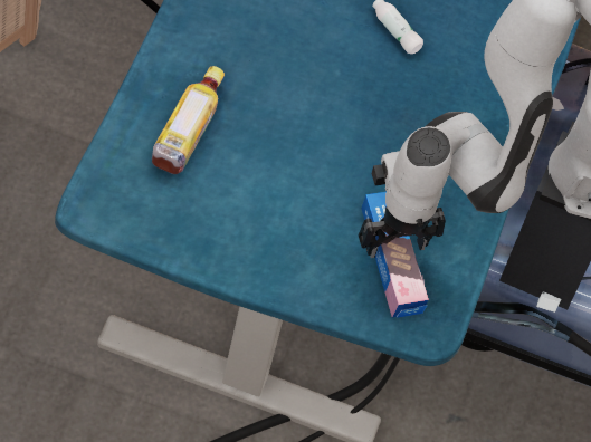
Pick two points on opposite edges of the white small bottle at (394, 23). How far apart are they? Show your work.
Actual size ≈ 11.3 cm
Opposite edges: (378, 4), (418, 50)
Size in pixels = √((418 − 378)² + (50 − 4)²) = 61 px
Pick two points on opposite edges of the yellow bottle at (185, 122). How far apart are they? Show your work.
Actual size ≈ 6.5 cm
Opposite edges: (171, 115), (203, 132)
Size in pixels = √((203 − 171)² + (132 − 115)²) = 36 px
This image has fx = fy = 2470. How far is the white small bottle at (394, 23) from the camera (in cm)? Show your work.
Distance from the camera = focal length × actual size ÷ size in pixels = 2470 × 11.3 ÷ 61 = 457.6 cm
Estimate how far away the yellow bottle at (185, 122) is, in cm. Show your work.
Distance from the camera = focal length × actual size ÷ size in pixels = 2470 × 6.5 ÷ 36 = 446.0 cm
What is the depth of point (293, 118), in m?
4.36
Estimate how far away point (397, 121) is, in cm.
439.8
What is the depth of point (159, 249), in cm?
418.4
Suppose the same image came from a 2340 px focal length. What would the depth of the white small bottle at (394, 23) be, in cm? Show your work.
Distance from the camera = focal length × actual size ÷ size in pixels = 2340 × 11.3 ÷ 61 = 433.5 cm
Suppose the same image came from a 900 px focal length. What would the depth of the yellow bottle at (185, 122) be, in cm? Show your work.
Distance from the camera = focal length × actual size ÷ size in pixels = 900 × 6.5 ÷ 36 = 162.5 cm
